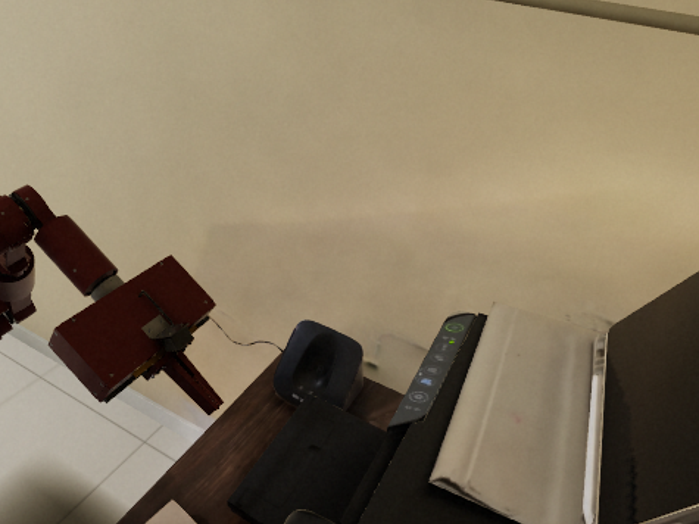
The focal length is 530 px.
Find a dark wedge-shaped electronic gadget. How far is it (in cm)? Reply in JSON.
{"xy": [328, 359], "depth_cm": 70.4}
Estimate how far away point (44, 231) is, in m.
0.576
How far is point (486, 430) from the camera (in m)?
0.451
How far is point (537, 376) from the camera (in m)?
0.506
